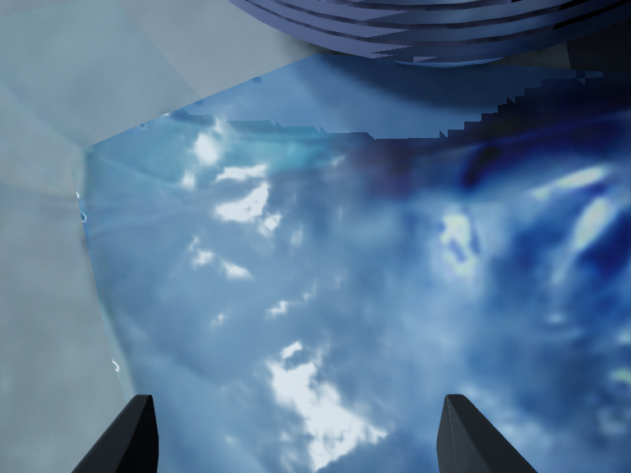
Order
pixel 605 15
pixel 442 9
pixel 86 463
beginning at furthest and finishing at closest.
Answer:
pixel 605 15
pixel 442 9
pixel 86 463

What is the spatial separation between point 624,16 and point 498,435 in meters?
0.44

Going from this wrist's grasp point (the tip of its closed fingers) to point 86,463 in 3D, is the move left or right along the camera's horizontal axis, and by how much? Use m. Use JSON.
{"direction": "left", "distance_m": 0.029}

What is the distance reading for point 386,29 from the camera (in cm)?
45.1

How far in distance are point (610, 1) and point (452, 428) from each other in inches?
15.84

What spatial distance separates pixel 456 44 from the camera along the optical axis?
465mm

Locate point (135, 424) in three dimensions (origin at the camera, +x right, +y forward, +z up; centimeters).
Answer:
(-2.8, 10.6, -2.9)

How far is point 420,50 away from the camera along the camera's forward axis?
0.47 meters

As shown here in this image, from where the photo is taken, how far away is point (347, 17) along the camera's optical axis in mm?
444

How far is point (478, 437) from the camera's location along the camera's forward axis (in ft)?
0.34

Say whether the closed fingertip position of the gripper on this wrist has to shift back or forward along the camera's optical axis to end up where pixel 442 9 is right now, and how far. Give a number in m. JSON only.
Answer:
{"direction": "forward", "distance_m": 0.297}

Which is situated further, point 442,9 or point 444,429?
point 442,9

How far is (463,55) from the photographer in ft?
1.56

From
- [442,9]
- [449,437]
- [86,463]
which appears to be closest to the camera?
[86,463]

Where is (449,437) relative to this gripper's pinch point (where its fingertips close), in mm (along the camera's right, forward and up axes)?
(26, -5, -2)

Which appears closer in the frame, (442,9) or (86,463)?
(86,463)

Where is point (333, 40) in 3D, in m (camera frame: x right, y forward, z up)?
(0.012, 0.489, 0.140)

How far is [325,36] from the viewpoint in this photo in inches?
19.17

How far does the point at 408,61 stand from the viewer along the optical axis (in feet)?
1.62

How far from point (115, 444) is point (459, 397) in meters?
0.06

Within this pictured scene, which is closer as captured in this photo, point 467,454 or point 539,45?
point 467,454

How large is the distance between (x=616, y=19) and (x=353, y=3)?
0.18m

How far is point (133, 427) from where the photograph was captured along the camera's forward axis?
10.5cm

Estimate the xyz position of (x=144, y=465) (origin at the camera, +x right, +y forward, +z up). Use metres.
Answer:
(-0.028, 0.111, -0.037)

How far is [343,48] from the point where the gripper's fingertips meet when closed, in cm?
41.1

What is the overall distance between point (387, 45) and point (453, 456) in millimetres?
398

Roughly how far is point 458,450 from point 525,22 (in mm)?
385
